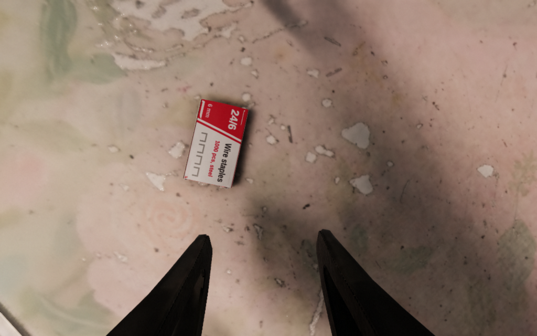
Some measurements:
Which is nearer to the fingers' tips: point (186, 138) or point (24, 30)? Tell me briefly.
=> Closer one's point (186, 138).
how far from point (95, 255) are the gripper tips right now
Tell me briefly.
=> Roughly 11.9 cm.
